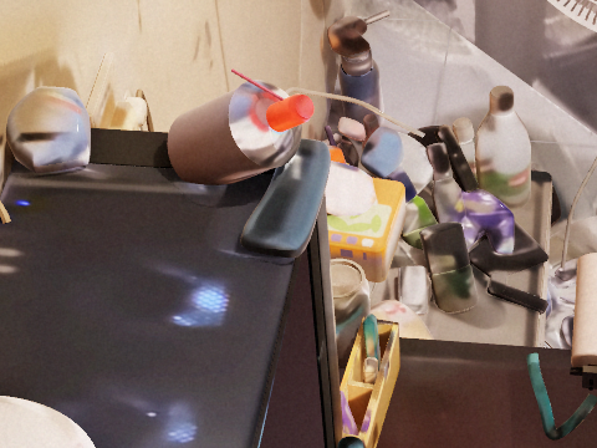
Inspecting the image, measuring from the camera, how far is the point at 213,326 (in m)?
1.222

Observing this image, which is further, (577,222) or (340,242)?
(577,222)

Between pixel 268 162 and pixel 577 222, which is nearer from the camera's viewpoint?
pixel 268 162

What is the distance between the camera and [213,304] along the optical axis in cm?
123.6

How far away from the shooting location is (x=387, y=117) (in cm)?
225.5

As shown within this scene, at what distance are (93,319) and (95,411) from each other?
0.082 meters

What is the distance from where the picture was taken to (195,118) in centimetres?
130.3

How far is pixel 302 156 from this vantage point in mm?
1306

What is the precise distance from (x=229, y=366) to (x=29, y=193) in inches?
9.20

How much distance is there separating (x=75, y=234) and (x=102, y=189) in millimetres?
48

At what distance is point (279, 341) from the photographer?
122.2 cm

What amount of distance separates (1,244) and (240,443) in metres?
0.259

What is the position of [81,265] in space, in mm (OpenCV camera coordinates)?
(-153, 29, 1271)

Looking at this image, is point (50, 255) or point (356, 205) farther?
point (356, 205)

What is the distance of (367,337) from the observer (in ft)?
5.470

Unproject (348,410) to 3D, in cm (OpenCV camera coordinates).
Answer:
(4.5, 16.6, 160.9)

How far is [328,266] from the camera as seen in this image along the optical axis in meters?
1.429

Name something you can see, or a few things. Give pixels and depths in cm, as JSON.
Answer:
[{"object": "glasses case", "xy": [286, 232], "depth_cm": 124.9}, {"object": "brownish-grey cylinder", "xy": [244, 125], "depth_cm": 126.3}, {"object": "turquoise strap", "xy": [537, 390], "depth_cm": 168.8}]
